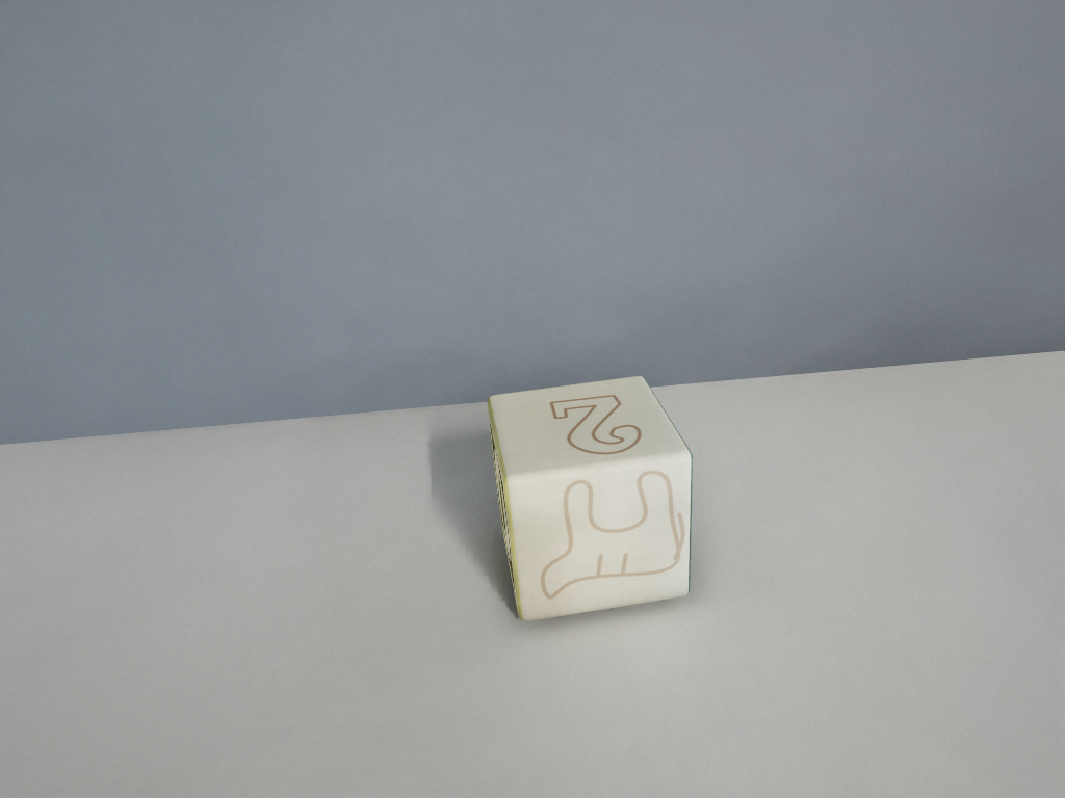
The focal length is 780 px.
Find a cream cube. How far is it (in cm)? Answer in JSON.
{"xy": [602, 447], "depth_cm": 12.8}
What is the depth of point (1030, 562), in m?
0.141
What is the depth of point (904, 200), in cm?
19.1
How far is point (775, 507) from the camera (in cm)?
16.1
